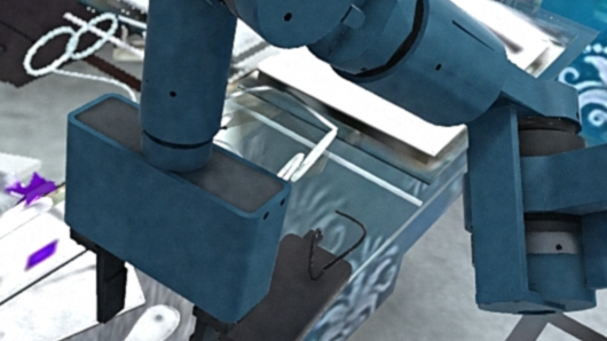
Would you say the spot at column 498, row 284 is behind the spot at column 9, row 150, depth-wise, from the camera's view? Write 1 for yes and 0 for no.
0
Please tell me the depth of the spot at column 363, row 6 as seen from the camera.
18.1 inches
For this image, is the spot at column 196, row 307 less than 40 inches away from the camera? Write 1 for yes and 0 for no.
1
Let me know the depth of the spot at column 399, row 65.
18.6 inches
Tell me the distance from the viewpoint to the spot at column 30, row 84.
26.4 inches
